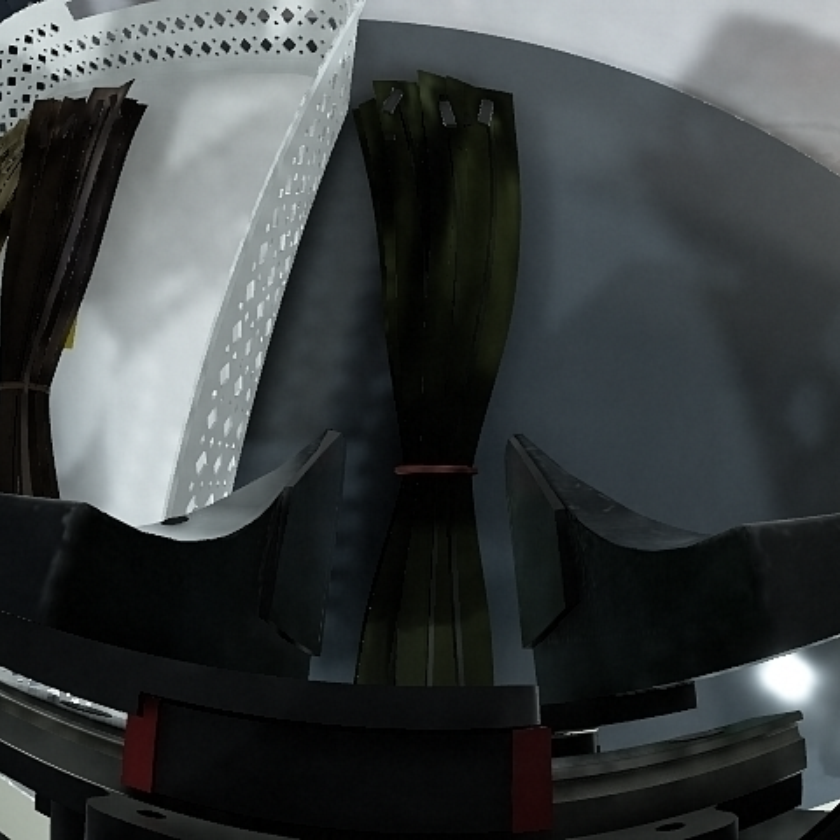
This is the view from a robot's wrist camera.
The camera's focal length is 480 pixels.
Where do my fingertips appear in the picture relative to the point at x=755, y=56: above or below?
Below
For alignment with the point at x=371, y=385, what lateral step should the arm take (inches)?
0.7 in to the left
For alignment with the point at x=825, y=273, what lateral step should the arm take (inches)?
8.0 in to the right
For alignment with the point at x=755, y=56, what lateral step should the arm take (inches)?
6.6 in to the right
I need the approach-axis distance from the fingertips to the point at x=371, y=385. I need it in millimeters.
Around 25 mm
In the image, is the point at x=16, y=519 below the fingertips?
Yes
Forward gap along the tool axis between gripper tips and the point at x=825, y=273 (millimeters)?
Around 85 mm
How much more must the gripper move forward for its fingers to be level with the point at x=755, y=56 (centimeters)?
Around 16.0 cm
